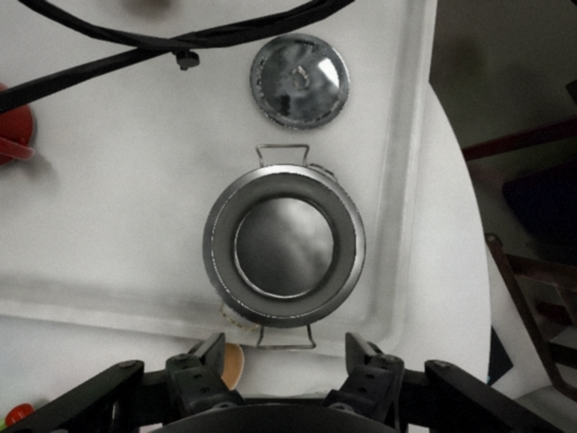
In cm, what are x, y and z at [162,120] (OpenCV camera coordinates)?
(-12.1, -9.2, 25.3)

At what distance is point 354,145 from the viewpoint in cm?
27.0

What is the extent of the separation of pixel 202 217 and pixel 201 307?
8.1 centimetres

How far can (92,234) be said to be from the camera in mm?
238

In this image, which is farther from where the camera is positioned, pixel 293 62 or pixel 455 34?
pixel 455 34

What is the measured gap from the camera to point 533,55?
1166mm

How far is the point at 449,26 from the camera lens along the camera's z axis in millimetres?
1136

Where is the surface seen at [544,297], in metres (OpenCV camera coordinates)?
(1.046, 0.329, 1.075)

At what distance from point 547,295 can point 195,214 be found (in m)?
1.451

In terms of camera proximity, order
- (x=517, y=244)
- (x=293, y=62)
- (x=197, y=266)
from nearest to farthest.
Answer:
(x=197, y=266) < (x=293, y=62) < (x=517, y=244)

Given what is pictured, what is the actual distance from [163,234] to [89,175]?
0.086m

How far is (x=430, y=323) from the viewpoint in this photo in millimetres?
267

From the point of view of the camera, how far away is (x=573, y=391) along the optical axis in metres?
0.629

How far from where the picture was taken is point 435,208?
27.8 centimetres

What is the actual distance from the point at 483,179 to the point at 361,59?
1094mm

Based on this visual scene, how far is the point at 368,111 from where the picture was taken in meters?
0.275

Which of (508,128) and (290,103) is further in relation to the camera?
(508,128)
